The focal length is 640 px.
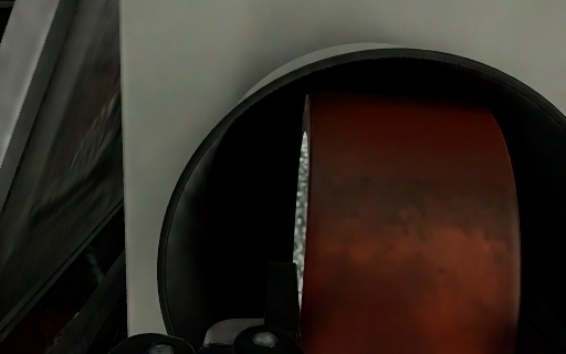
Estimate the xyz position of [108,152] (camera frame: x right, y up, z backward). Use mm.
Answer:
(-160, 23, -587)

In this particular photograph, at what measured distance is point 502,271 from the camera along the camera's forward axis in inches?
5.55

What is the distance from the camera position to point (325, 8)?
0.785 feet

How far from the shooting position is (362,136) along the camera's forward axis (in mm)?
155

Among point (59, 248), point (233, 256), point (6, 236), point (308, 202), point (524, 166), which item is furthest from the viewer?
point (59, 248)

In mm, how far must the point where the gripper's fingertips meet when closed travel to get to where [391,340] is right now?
27

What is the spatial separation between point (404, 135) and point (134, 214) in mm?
142

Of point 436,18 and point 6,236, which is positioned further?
point 6,236

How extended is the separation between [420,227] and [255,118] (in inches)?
4.37

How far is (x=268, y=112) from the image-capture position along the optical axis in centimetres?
24.2

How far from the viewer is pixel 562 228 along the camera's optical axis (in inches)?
7.95

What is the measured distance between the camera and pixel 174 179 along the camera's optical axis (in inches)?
10.16

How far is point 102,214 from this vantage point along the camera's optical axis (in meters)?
0.71

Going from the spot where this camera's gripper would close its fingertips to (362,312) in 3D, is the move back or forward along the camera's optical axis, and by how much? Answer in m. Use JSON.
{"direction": "back", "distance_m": 0.027}

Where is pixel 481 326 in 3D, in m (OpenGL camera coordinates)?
(0.044, -0.033, -0.141)

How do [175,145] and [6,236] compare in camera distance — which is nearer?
[175,145]

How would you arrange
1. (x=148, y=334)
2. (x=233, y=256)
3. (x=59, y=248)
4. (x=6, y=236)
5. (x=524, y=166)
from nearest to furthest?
(x=148, y=334) → (x=524, y=166) → (x=233, y=256) → (x=6, y=236) → (x=59, y=248)

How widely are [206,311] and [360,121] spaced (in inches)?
3.51

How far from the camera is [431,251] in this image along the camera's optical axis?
14.2 cm

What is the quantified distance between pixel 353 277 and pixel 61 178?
360 mm

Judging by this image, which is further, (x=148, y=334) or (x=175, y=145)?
(x=175, y=145)

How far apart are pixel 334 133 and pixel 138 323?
0.16m

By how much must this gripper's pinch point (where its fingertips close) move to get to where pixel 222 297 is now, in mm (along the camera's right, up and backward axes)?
(-50, -11, -63)

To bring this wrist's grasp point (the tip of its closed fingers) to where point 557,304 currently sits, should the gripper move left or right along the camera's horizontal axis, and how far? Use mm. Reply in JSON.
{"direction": "right", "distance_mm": 58}

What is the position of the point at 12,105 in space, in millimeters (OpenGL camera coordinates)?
(-134, 35, -316)

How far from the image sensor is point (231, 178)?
0.812 ft

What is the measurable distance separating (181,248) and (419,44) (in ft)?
0.39
